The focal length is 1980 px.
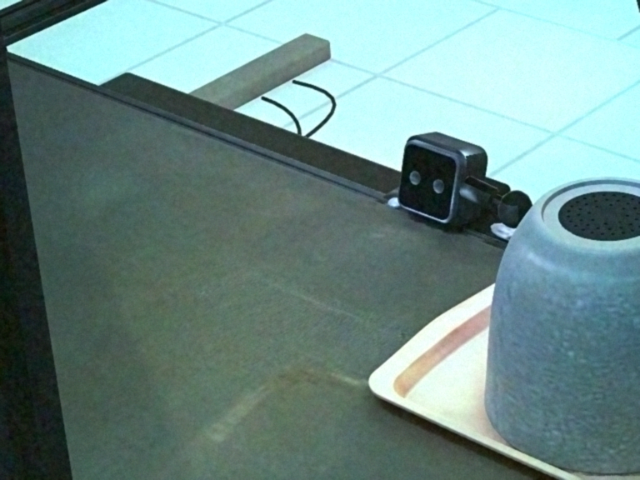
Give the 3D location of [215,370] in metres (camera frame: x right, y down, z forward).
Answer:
(-0.056, 0.070, 1.060)

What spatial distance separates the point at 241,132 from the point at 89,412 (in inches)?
33.33

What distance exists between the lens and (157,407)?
1.033 m

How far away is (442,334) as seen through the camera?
1.055m

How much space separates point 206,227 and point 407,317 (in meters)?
0.162

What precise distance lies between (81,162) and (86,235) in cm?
9.6

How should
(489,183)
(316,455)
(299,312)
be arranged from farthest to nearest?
(489,183)
(299,312)
(316,455)

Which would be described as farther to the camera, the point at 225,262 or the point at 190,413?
the point at 225,262

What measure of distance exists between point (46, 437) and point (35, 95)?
4.131ft

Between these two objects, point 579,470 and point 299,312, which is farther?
point 299,312

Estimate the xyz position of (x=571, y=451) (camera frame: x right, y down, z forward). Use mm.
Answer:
(121, 102, 953)

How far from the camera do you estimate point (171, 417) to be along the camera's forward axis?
3.365 ft

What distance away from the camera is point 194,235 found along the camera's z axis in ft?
3.893

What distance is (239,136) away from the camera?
1.852 m

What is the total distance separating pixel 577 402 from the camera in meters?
0.940

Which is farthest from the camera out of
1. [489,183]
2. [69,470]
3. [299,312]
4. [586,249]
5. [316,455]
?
[489,183]

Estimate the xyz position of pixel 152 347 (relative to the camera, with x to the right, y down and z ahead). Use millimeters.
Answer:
(-92, 59, 1084)

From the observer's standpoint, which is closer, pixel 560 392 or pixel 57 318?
pixel 560 392

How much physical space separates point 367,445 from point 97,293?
0.220 metres

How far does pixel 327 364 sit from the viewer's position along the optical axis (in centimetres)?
105.8

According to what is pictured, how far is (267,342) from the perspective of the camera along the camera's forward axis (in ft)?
3.546

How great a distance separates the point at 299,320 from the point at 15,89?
0.376 metres

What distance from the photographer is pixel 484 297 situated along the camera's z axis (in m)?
1.083
